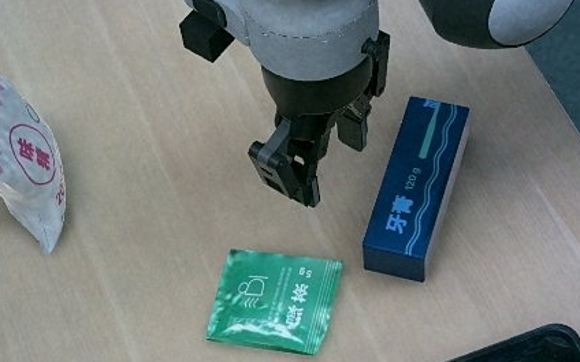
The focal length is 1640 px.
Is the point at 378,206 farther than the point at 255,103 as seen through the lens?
No

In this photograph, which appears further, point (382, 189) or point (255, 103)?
point (255, 103)

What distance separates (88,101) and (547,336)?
469 millimetres

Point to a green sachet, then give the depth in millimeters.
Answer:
[245, 303], 1345 millimeters

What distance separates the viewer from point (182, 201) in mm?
1412

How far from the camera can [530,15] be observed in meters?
0.943

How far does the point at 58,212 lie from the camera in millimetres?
1385

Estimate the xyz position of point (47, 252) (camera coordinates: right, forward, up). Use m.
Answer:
(-0.206, 1.390, -0.060)

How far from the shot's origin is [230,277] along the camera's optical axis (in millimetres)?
1365

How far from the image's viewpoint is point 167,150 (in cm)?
144.2

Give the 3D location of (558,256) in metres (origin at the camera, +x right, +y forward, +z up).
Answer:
(0.221, 1.357, -0.062)

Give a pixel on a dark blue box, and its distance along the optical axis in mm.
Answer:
(402,247), 1324 mm

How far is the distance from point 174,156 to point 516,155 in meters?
0.296

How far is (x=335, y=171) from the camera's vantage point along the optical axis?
1418 mm

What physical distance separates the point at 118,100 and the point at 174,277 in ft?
0.641

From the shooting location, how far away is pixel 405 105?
1.450 metres

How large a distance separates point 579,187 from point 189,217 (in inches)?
13.02

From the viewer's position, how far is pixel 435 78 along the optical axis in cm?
146.4
